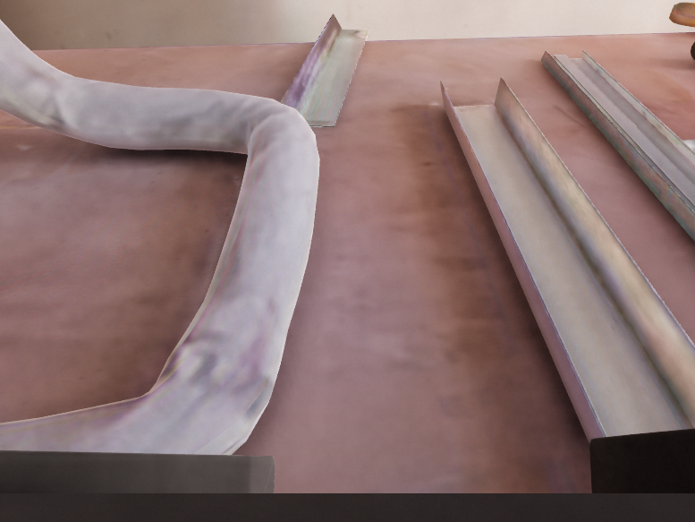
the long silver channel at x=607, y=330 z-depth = 193 millimetres
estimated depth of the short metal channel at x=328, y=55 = 425 millimetres
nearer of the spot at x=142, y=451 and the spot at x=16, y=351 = the spot at x=142, y=451
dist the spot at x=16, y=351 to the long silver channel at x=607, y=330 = 247 millimetres
